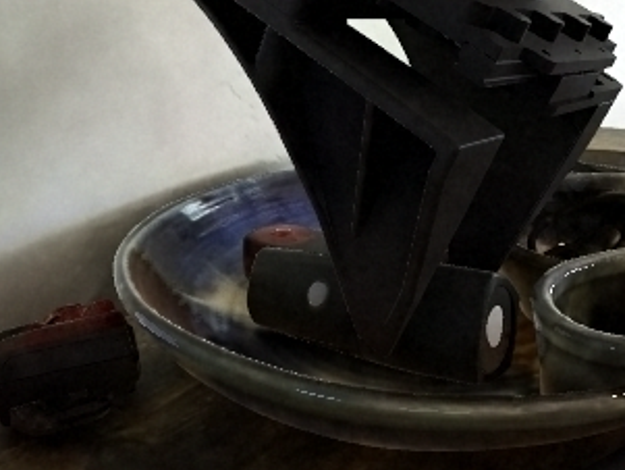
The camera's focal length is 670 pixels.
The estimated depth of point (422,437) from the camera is 15 cm.
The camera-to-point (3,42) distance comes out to 25 cm.
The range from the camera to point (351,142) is 17 cm.
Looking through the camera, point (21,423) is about 21 cm away.
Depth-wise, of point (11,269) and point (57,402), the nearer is point (57,402).
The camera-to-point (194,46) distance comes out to 33 cm.
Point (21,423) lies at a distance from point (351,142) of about 15 cm.
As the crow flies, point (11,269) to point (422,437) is 20 cm.
